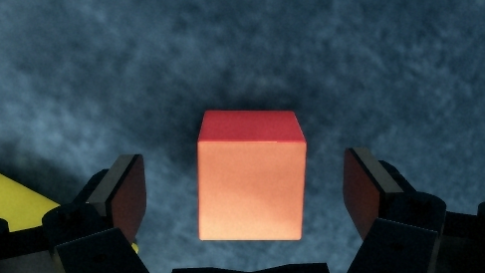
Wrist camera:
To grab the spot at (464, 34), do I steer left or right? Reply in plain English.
To line up with the spot at (464, 34), the gripper must shift right.
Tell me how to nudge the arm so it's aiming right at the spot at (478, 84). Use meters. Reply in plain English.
To center the spot at (478, 84) on the tool axis, the gripper moves 0.097m to the right and 0.026m up.
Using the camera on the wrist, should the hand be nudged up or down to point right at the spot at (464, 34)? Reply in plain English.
For pointing at the spot at (464, 34), the required shift in the wrist image is up.
